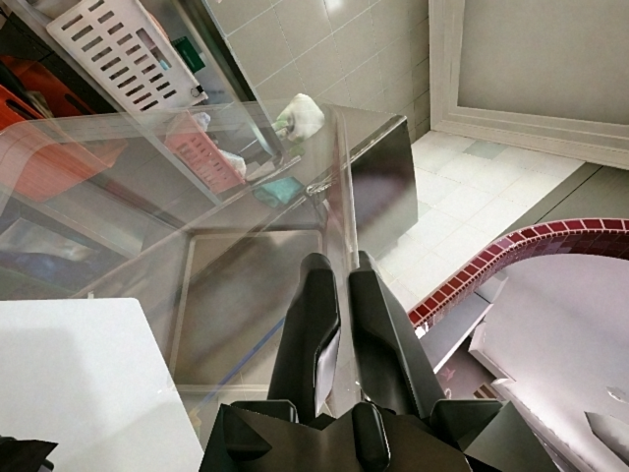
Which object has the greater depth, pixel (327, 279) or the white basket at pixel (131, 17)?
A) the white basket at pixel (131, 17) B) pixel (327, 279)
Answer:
A
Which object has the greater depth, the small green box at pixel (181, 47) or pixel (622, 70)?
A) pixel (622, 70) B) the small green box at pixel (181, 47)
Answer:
A
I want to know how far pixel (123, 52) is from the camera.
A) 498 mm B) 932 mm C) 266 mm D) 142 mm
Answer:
A
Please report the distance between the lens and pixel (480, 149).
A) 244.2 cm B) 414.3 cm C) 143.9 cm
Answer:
C
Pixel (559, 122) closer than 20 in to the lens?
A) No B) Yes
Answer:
A
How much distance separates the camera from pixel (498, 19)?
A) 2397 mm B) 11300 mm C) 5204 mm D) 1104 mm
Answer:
D
